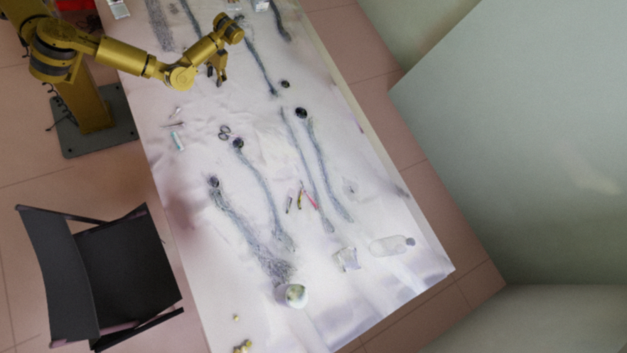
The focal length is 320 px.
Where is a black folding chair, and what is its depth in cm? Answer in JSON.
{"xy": [130, 287], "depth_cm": 147.1}
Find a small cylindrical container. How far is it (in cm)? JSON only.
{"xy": [288, 294], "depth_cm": 100.5}
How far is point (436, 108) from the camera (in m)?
2.296
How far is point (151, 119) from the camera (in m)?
1.336
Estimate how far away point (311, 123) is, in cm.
151.0
